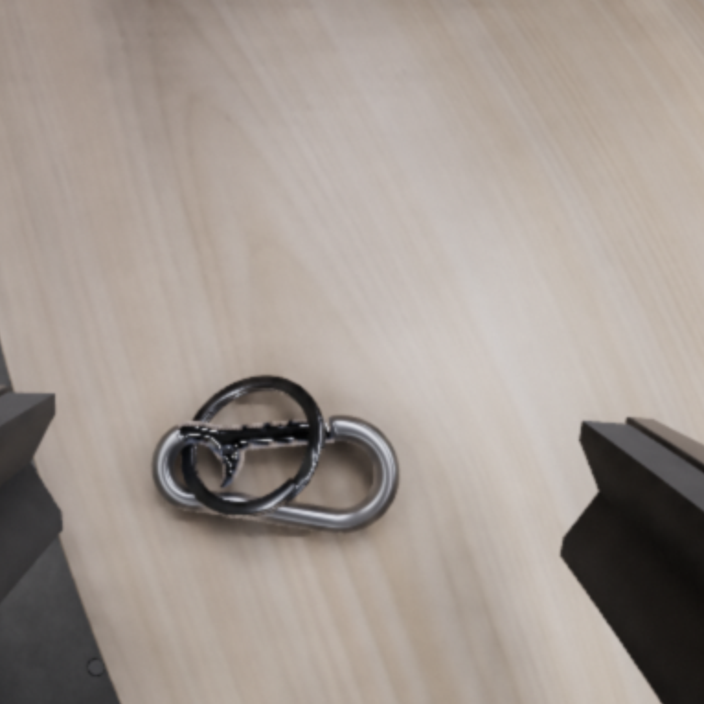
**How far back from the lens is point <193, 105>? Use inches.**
Approximately 6.5 in.

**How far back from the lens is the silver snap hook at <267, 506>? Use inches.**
Approximately 5.0 in.

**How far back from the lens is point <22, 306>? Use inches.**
Approximately 5.9 in.

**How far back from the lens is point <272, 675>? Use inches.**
Approximately 5.2 in.

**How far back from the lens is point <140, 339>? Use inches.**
Approximately 5.9 in.

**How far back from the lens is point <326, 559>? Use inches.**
Approximately 5.5 in.

